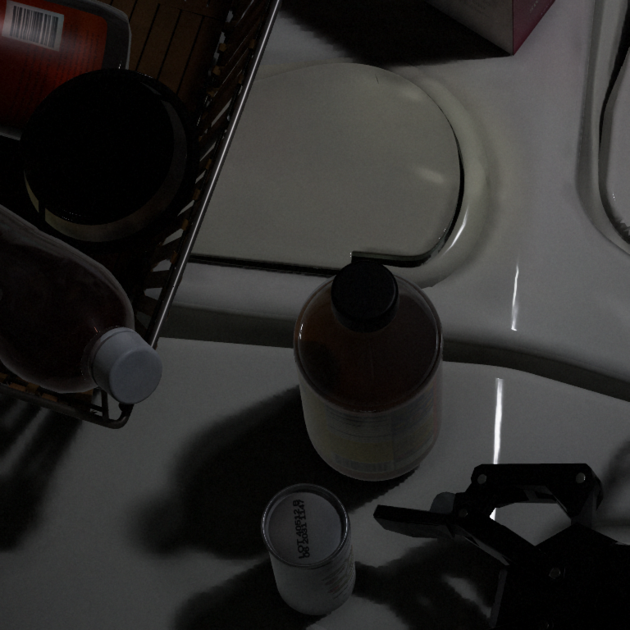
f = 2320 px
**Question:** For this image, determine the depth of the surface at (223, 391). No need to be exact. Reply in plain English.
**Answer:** The depth of the surface at (223, 391) is 120 cm.

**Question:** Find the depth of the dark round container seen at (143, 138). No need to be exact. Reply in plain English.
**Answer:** The estimated depth of the dark round container seen at (143, 138) from the camera is 120 cm.

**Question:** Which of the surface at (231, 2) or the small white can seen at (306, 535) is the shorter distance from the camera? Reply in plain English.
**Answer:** For the surface at (231, 2) versus the small white can seen at (306, 535), closer to the camera is the small white can seen at (306, 535).

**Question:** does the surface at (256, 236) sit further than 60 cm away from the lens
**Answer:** yes

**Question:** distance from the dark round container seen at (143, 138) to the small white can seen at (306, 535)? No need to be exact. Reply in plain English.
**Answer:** The distance from the dark round container seen at (143, 138) to the small white can seen at (306, 535) is 24 cm.

